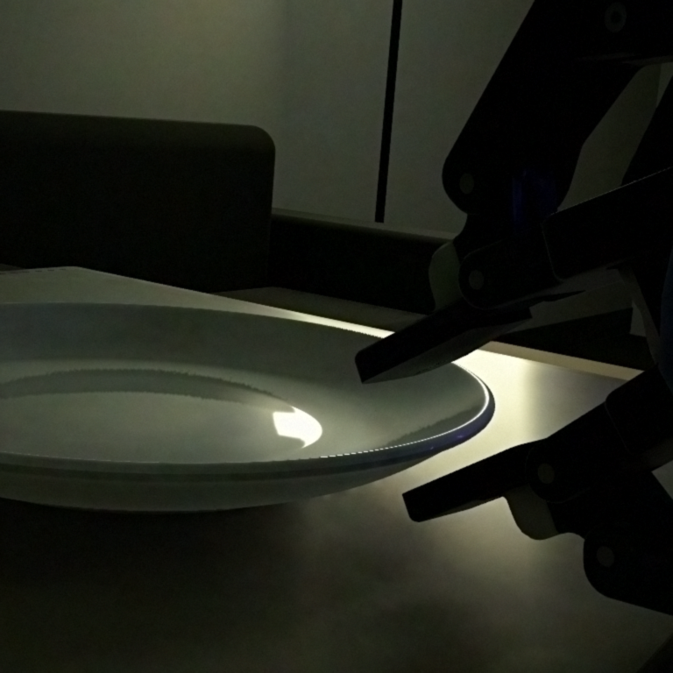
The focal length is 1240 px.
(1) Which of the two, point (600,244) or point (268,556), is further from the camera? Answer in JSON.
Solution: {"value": "point (268,556)"}
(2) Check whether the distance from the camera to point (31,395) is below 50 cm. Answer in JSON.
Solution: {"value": true}
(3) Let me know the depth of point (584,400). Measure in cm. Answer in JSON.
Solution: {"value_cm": 47}
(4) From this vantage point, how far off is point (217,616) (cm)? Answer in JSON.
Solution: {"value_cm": 25}
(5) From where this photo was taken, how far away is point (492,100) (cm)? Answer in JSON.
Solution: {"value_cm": 24}
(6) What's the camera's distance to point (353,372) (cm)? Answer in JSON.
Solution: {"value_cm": 40}
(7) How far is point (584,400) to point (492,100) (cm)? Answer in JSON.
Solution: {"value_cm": 25}
